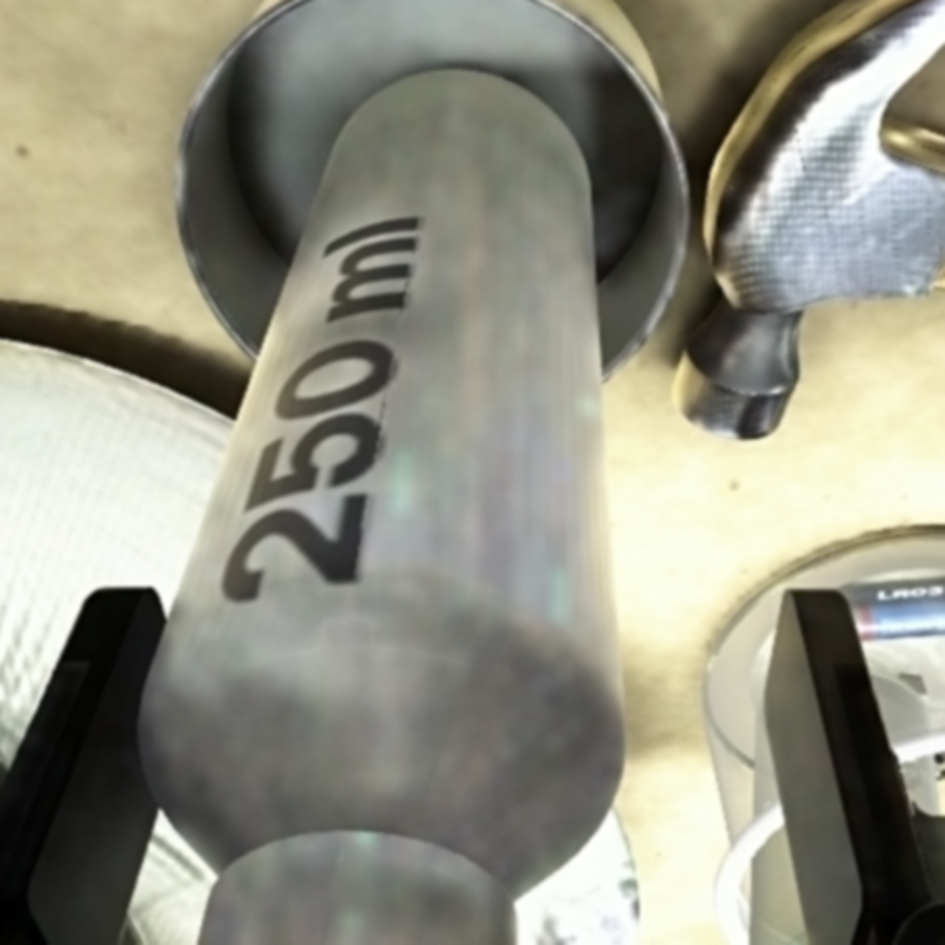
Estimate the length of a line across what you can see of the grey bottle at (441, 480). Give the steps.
Real span ≈ 4.6 cm
Opposite edges: (220, 462), (609, 495)
Span in the image = √((609 - 220)² + (495 - 462)²) = 390 px
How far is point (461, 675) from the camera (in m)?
0.103
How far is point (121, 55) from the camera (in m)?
0.210
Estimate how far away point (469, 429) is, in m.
0.125
